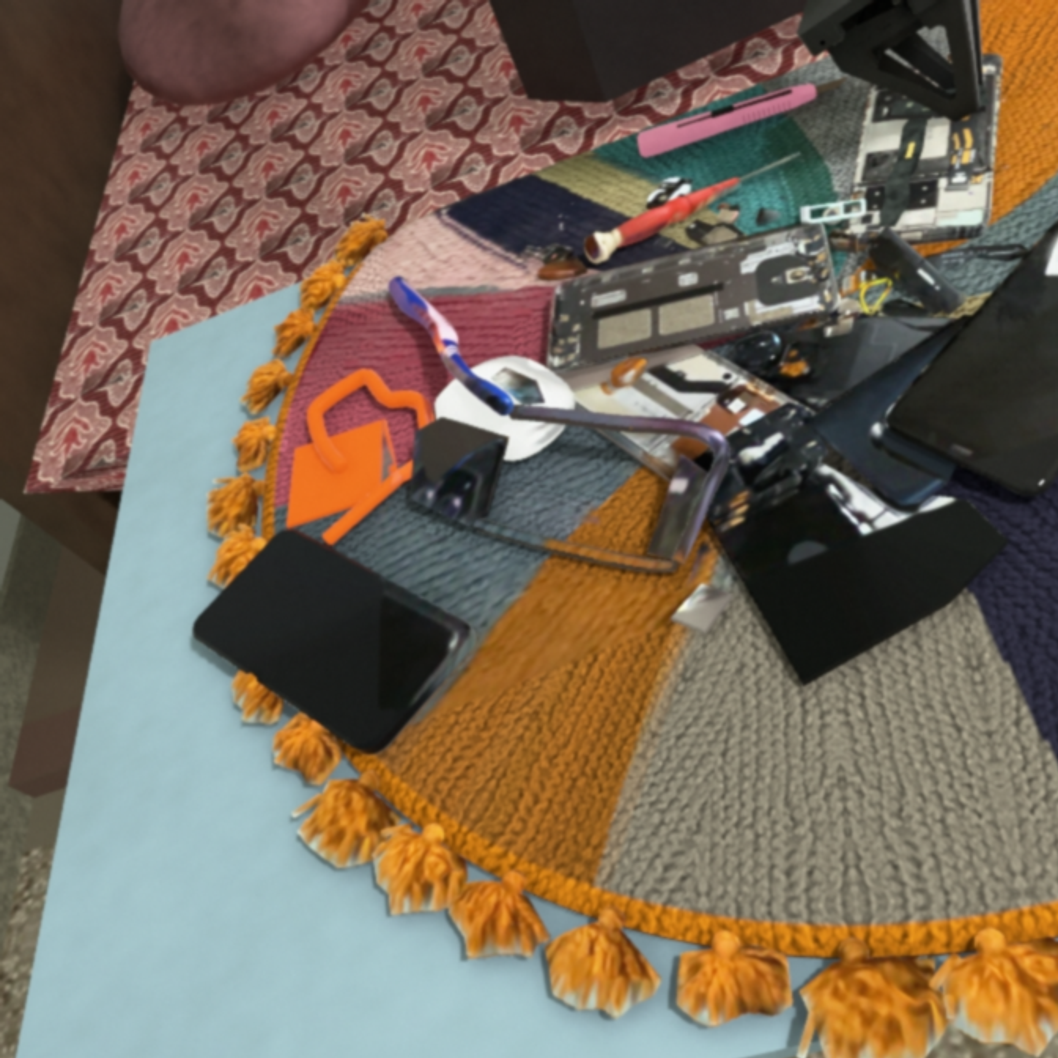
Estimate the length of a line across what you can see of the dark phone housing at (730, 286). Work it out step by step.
Actual size ≈ 15.1 cm
Edges: (549, 326), (832, 264)
Size in the image = √((832 − 549)² + (326 − 264)²) = 290 px
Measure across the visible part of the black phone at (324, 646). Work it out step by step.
Actual size ≈ 7.4 cm
Edges: (287, 701), (376, 573)
Size in the image = √((376 − 287)² + (701 − 573)²) = 156 px
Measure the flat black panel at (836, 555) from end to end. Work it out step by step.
Actual size ≈ 8.8 cm
Edges: (754, 602), (941, 496)
Size in the image = √((941 − 754)² + (602 − 496)²) = 215 px
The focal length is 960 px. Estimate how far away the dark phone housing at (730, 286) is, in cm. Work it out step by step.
Depth = focal length × actual size / size in the image = 960 × 15.1 / 290 = 50.0 cm
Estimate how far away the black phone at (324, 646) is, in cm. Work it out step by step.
Depth = focal length × actual size / size in the image = 960 × 7.4 / 156 = 45.5 cm
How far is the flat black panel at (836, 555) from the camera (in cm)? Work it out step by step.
Depth = focal length × actual size / size in the image = 960 × 8.8 / 215 = 39.3 cm
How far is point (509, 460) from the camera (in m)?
0.493
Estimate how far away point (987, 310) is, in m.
0.430
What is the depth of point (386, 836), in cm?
40.0
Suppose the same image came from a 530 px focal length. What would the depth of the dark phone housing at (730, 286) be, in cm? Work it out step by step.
Depth = focal length × actual size / size in the image = 530 × 15.1 / 290 = 27.6 cm
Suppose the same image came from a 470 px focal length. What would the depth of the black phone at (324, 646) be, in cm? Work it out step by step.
Depth = focal length × actual size / size in the image = 470 × 7.4 / 156 = 22.3 cm
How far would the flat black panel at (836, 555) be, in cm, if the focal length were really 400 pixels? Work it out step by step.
Depth = focal length × actual size / size in the image = 400 × 8.8 / 215 = 16.4 cm
